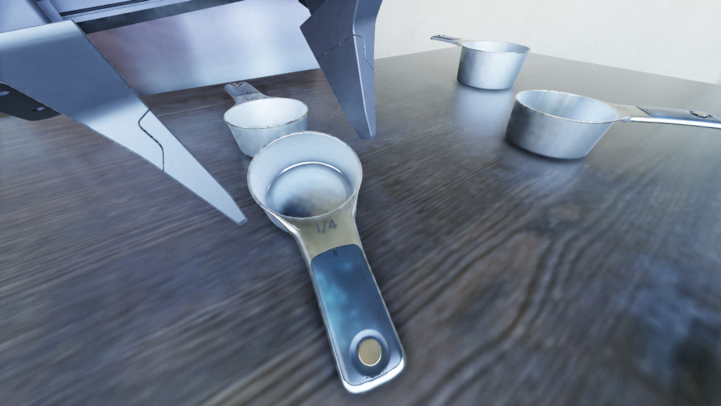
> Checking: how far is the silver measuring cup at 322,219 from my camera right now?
About 11.8 cm.
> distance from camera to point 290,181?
About 15.7 cm.
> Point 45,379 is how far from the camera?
About 8.9 cm.
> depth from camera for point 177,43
About 35.9 cm.
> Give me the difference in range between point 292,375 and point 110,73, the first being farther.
About 2.4 cm.
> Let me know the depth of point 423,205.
About 16.1 cm.
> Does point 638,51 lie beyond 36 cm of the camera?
Yes.
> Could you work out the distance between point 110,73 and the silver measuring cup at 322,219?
About 8.2 cm.
